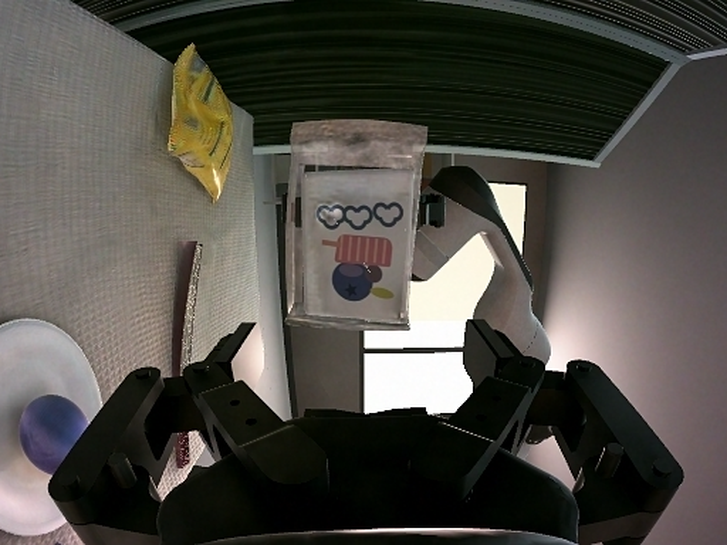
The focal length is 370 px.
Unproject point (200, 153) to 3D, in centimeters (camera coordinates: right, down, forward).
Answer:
(-21.2, -15.5, 42.9)

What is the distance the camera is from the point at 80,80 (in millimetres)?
233

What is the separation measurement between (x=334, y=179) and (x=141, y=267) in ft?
0.938

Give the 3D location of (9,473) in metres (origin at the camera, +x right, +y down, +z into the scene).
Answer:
(-0.261, 0.148, 0.148)

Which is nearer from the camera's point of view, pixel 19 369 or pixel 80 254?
pixel 19 369

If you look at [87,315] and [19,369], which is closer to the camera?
[19,369]

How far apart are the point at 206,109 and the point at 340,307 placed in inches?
14.41

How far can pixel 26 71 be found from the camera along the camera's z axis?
167mm

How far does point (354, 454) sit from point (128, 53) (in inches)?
17.50

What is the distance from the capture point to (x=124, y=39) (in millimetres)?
282

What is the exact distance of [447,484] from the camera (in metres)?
0.053

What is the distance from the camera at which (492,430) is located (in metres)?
0.068

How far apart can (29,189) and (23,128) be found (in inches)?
1.95

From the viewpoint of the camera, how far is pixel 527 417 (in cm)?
10.1

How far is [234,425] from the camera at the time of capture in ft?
0.231

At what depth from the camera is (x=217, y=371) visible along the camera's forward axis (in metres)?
0.102

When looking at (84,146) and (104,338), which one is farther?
(104,338)
